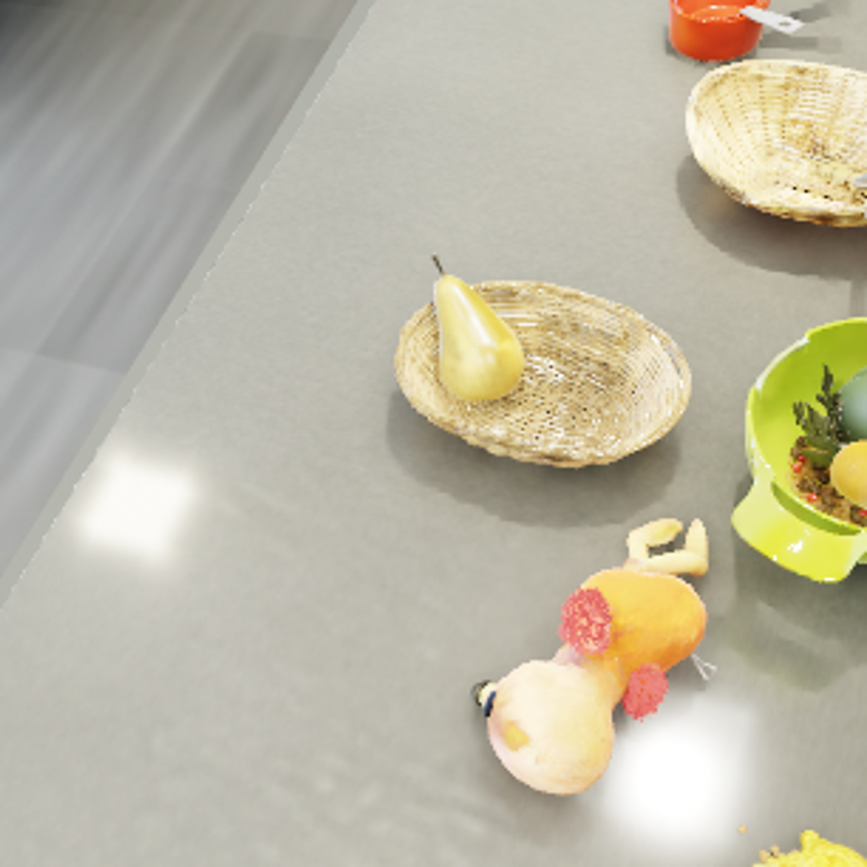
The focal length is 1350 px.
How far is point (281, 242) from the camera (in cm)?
123.9
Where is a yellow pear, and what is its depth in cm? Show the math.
Pixel: (491, 358)
Endpoints: (439, 330), (507, 324)
Size in the image = √((507 - 439)² + (330 - 324)²) = 68 px
True size ≈ 5.2 cm
Distance from the camera = focal length × true size / size in the image = 1350 × 5.2 / 68 = 103.2 cm
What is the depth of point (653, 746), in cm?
89.2
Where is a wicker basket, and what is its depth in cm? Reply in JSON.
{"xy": [624, 426], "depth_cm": 104.0}
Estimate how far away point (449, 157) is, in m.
1.267
